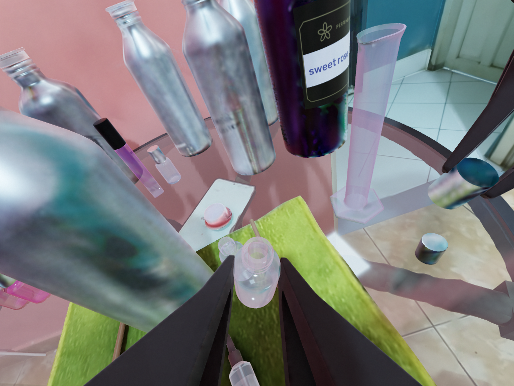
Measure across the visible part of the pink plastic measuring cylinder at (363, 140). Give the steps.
Actual size ≈ 16.0 cm
Edges: (354, 222), (378, 25)
Size in the image = √((378 − 354)² + (222 − 25)²) = 198 px
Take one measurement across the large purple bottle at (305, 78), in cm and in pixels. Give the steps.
Actual size ≈ 8.8 cm
Edges: (270, 78), (348, 78)
Size in the image = 348 − 270 = 78 px
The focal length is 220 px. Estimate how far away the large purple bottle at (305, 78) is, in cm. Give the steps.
Distance = focal length × actual size ÷ size in the image = 220 × 8.8 ÷ 78 = 24.8 cm
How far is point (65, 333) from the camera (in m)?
0.220
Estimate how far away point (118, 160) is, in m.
0.350
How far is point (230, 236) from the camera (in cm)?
24.9
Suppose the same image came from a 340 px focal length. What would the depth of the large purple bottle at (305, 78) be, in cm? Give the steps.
Distance = focal length × actual size ÷ size in the image = 340 × 8.8 ÷ 78 = 38.4 cm
